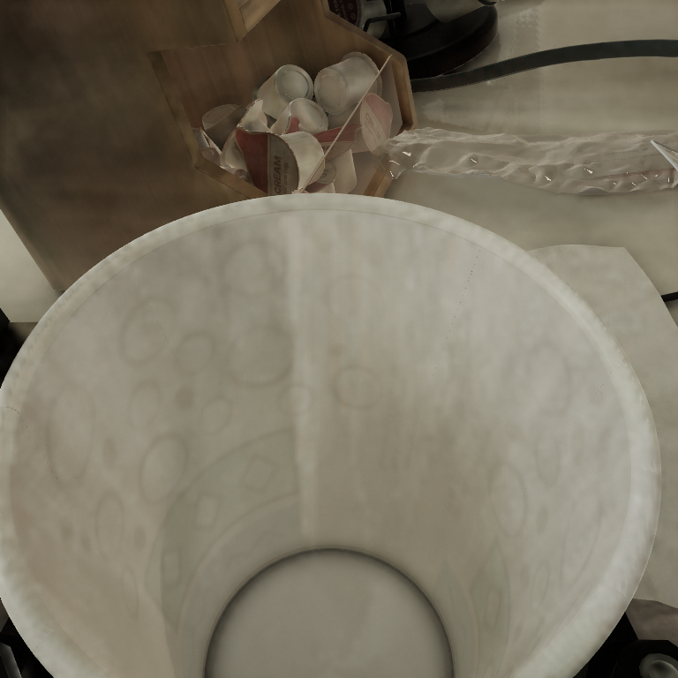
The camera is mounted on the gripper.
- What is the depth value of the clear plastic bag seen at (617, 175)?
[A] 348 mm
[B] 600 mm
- [A] 348 mm
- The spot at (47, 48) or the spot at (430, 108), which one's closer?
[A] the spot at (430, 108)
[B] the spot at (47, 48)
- [B] the spot at (47, 48)
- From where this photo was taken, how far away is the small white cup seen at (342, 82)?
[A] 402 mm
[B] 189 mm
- [A] 402 mm
